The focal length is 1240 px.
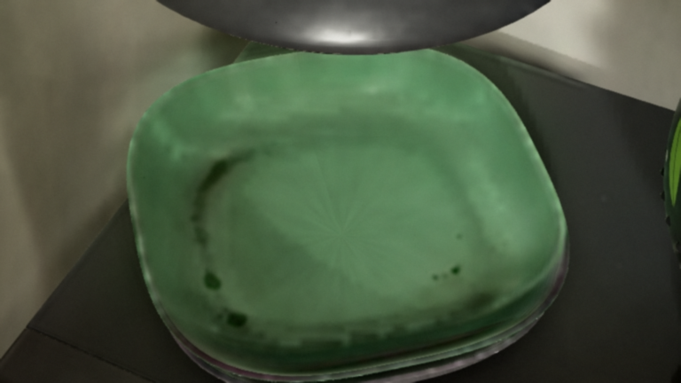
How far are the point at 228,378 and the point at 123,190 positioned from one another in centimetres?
23.9

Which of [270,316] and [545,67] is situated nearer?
[270,316]

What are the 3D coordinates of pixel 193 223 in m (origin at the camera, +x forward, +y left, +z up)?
(0.413, 0.049, -0.011)

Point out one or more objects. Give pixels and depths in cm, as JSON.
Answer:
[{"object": "green bowl", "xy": [356, 228], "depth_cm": 41.5}]

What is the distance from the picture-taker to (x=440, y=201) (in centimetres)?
42.4

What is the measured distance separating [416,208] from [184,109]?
87 millimetres

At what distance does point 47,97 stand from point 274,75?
10.7 centimetres

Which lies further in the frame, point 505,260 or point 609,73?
point 609,73

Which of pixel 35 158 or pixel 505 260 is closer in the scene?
pixel 505 260

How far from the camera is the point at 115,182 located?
0.575 metres

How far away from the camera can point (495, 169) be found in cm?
42.3

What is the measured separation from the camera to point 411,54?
17.41 inches

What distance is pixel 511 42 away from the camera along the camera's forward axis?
0.545 meters

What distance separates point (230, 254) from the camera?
407 mm

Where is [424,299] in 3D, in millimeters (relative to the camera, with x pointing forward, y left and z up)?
(397, -27, -34)

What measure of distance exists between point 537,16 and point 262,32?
0.294 m

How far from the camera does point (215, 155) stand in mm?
433

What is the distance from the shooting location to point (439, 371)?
0.366 metres
